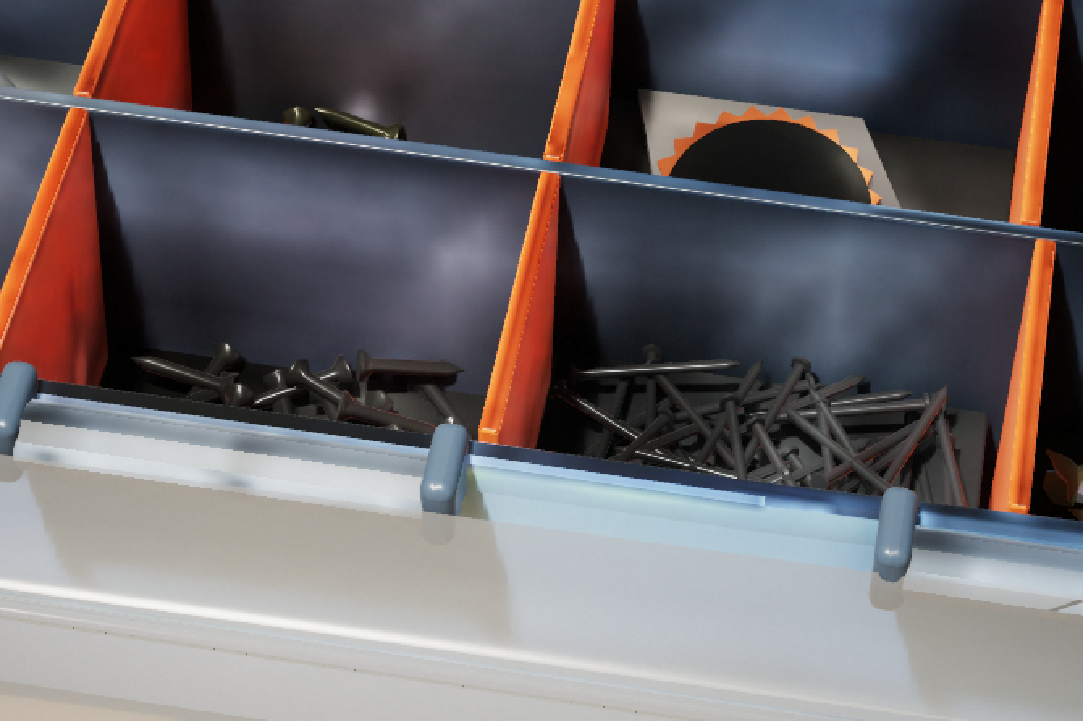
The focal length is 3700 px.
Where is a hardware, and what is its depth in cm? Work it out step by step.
Pixel: (337, 117)
Endpoints: (321, 115), (398, 132)
Apparent size = √((398 - 321)² + (132 - 115)²) = 79 px
Real size ≈ 1.1 cm
Distance = focal length · real size / apparent size = 3700 · 1.1 / 79 = 51.5 cm
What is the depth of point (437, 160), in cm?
44.5
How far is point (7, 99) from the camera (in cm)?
45.0
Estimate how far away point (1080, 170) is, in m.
0.496
